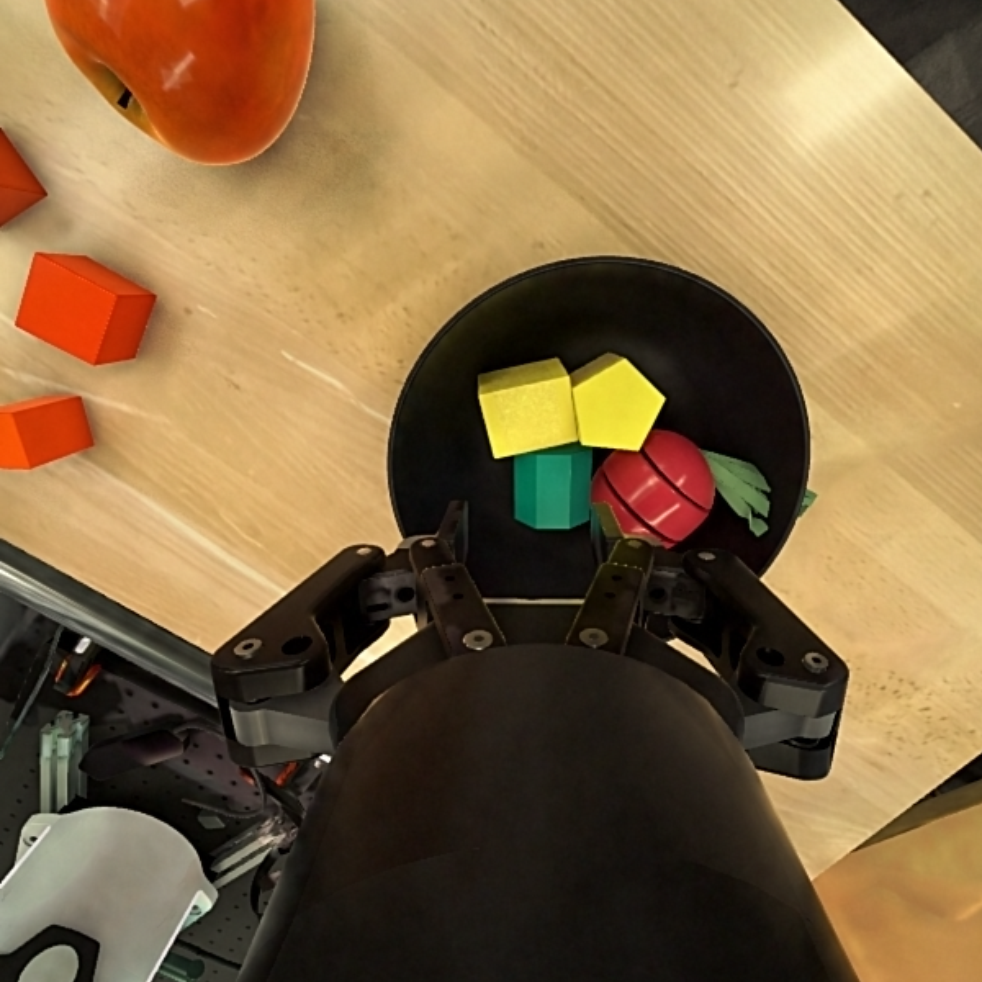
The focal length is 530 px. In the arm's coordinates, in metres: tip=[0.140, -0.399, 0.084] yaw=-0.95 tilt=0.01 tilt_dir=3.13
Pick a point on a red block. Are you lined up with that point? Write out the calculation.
Red block: at (63, 432)
Going straight down, the gripper lands at: (529, 489)
Offset right in the image ~ -0.231 m
Offset up in the image ~ 0.020 m
Image right, in the arm's axes = (cos(yaw), sin(yaw)) = (cos(-0.95), sin(-0.95)) = (0.582, -0.813)
Image up, in the arm's axes = (-sin(yaw), cos(yaw)) = (0.813, 0.582)
Move = offset right * image right + offset up * image up = -0.231 * (0.582, -0.813) + 0.020 * (0.813, 0.582) = (-0.118, 0.199) m
Goal = tip + move = (0.140, -0.399) + (-0.118, 0.199) = (0.022, -0.200) m
Length of the move = sqrt((-0.118)**2 + 0.199**2) = 0.231 m
Lined up (within 0.02 m)? 0.231 >= 0.02, so no
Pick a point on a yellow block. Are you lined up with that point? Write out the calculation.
Yellow block: at (516, 405)
Going straight down, the gripper lands at: (529, 489)
Offset right in the image ~ -0.006 m
Offset up in the image ~ 0.042 m
Image right, in the arm's axes = (cos(yaw), sin(yaw)) = (cos(-0.95), sin(-0.95)) = (0.582, -0.813)
Image up, in the arm's axes = (-sin(yaw), cos(yaw)) = (0.813, 0.582)
Move = offset right * image right + offset up * image up = -0.006 * (0.582, -0.813) + 0.042 * (0.813, 0.582) = (0.031, 0.029) m
Goal = tip + move = (0.140, -0.399) + (0.031, 0.029) = (0.171, -0.370) m
Length of the move = sqrt(0.031**2 + 0.029**2) = 0.042 m
Lined up (within 0.02 m)? 0.042 >= 0.02, so no
